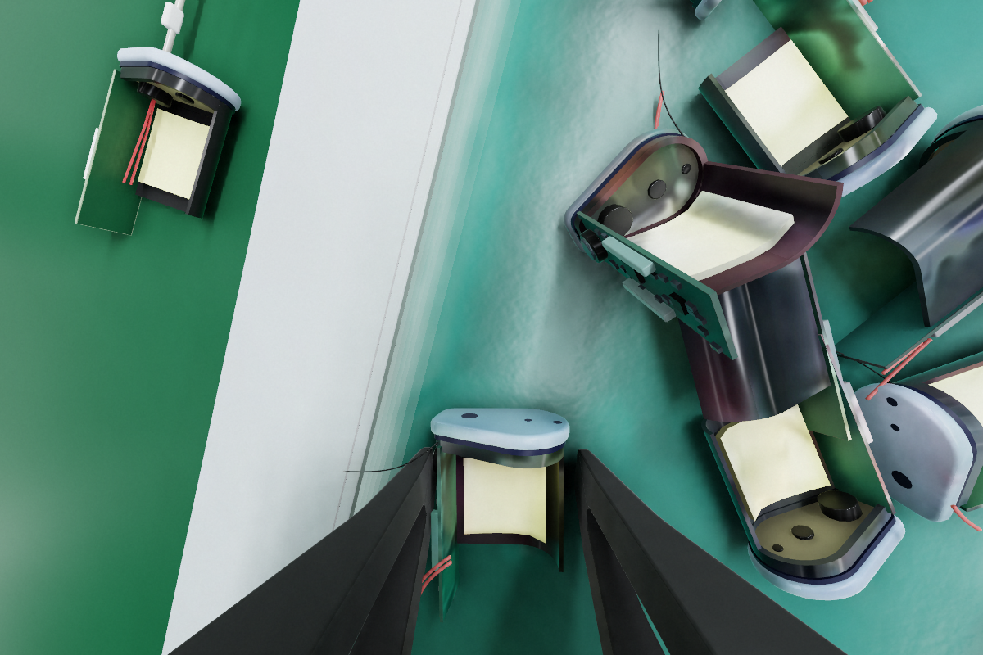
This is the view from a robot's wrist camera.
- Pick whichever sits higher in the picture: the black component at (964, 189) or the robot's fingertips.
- The black component at (964, 189) is higher in the picture.
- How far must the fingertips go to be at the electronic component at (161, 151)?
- roughly 149 millimetres
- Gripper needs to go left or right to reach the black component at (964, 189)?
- For the black component at (964, 189), it's right.
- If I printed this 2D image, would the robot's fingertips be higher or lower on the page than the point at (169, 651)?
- The robot's fingertips are higher in the 2D image.
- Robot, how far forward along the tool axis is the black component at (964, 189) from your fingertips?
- Estimated 7 millimetres.
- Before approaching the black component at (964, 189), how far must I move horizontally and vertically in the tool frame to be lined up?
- The gripper should go 95 millimetres right and 74 millimetres up.
